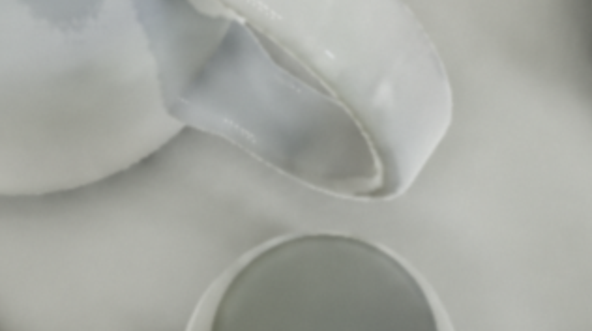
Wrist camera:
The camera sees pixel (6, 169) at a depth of 22.8 cm.
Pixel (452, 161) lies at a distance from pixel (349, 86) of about 7.9 cm.
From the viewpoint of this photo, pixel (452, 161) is 25.1 cm away.
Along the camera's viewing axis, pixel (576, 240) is 24.8 cm out.
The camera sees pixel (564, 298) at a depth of 24.5 cm.
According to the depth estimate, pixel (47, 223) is 24.8 cm from the camera.
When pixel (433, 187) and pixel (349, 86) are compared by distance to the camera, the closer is pixel (349, 86).
